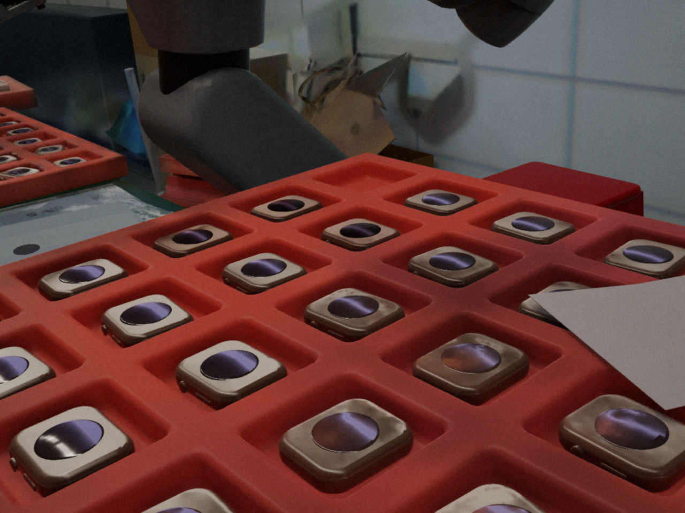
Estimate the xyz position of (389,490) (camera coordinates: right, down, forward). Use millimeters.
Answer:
(16, 78, 262)

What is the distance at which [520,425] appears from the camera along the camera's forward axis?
0.292 m

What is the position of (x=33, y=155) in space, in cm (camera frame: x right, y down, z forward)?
(-40.3, -13.3, 103.1)

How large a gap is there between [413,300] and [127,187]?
2.126 ft

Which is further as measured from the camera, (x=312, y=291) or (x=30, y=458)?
(x=312, y=291)

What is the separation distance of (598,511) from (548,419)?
5.6 centimetres

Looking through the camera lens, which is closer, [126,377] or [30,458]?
[30,458]

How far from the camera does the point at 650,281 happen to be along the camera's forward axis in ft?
1.294

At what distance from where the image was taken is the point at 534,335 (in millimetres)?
352

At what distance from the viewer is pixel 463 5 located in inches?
32.20

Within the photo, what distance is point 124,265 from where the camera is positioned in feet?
1.568

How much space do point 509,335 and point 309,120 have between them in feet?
7.053

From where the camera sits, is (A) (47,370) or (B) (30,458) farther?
(A) (47,370)

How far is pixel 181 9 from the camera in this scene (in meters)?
0.964

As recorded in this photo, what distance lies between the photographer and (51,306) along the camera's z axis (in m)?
0.411

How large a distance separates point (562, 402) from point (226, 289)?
18.7 cm

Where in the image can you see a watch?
[358, 452]

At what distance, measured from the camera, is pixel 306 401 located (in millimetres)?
322
